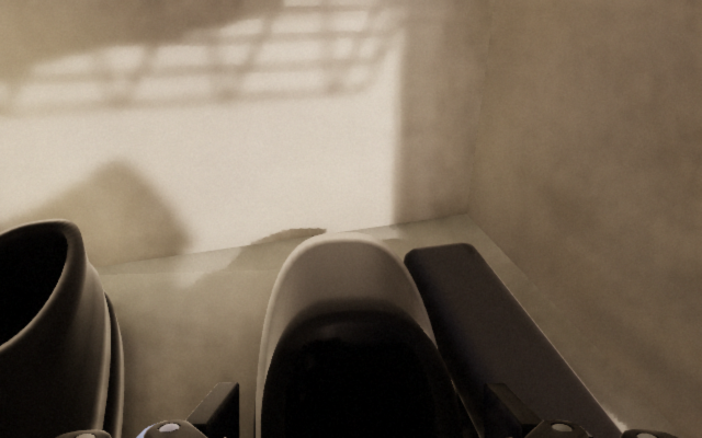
aim check on pixel (344, 437), tolerance 0.9 cm
Answer yes or no. Answer: no
What's the left-right and up-down distance between where the gripper is pointing and pixel (646, 52)? Use a full sentence. Answer: To center pixel (646, 52) on the tool axis, the gripper moves 12.8 cm right and 14.3 cm up.
I need to know whether pixel (81, 311) is less than 7 cm from the hand's fingertips. Answer yes or no. Answer: no
